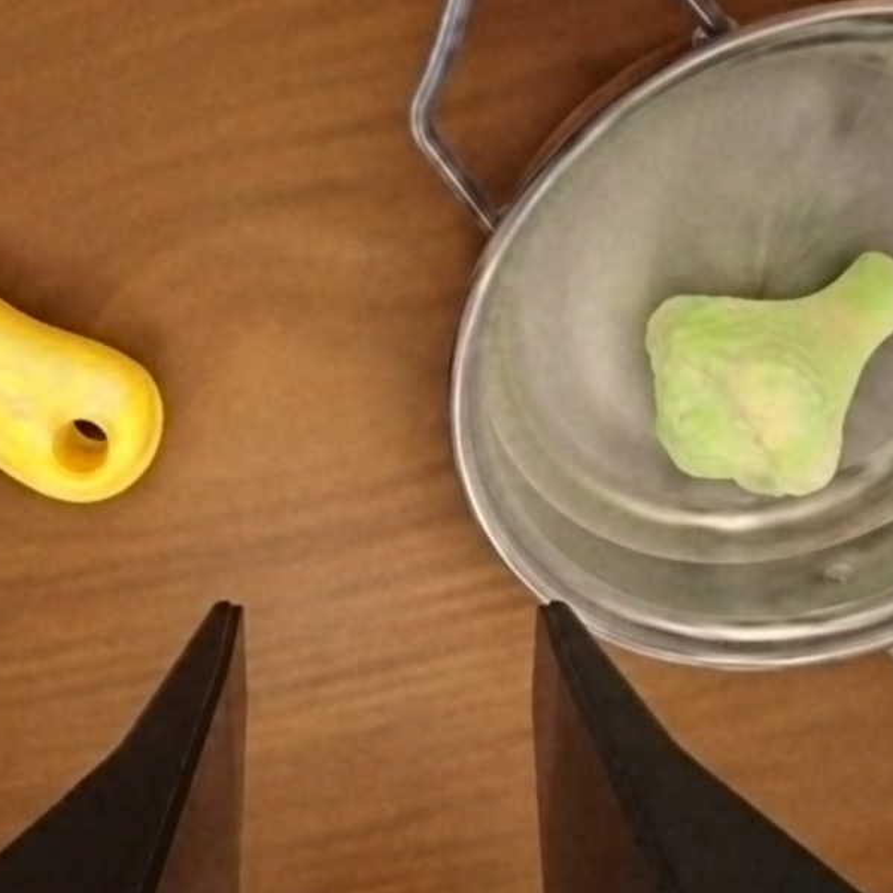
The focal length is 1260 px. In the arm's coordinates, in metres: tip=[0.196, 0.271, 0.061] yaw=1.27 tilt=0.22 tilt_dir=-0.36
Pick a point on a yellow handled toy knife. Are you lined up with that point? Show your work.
Yellow handled toy knife: at (39, 386)
Going straight down, the gripper lands at: (384, 293)
Offset right in the image ≈ -0.052 m
Offset up in the image ≈ -0.008 m
Image right, in the arm's axes = (cos(yaw), sin(yaw)) = (cos(1.27), sin(1.27)) = (0.296, 0.955)
Image up, in the arm's axes = (-sin(yaw), cos(yaw)) = (-0.955, 0.296)
Move = offset right × image right + offset up × image up = -0.052 × (0.296, 0.955) + (-0.008) × (-0.955, 0.296) = (-0.008, -0.052) m
New position = tip + move = (0.196, 0.271) + (-0.008, -0.052) = (0.188, 0.219) m
Length of the move = √((-0.008)² + (-0.052)²) = 0.053 m
Lined up (within 0.02 m)? 0.053 ≥ 0.02, so no
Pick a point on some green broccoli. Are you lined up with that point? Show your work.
Green broccoli: at (714, 367)
Going straight down, the gripper lands at: (384, 293)
Offset right in the image ≈ 0.046 m
Offset up in the image ≈ 0.002 m
Image right, in the arm's axes = (cos(yaw), sin(yaw)) = (cos(1.27), sin(1.27)) = (0.296, 0.955)
Image up, in the arm's axes = (-sin(yaw), cos(yaw)) = (-0.955, 0.296)
Move = offset right × image right + offset up × image up = 0.046 × (0.296, 0.955) + 0.002 × (-0.955, 0.296) = (0.012, 0.045) m
New position = tip + move = (0.196, 0.271) + (0.012, 0.045) = (0.208, 0.316) m
Length of the move = √(0.012² + 0.045²) = 0.047 m
Lined up (within 0.02 m)? 0.047 ≥ 0.02, so no
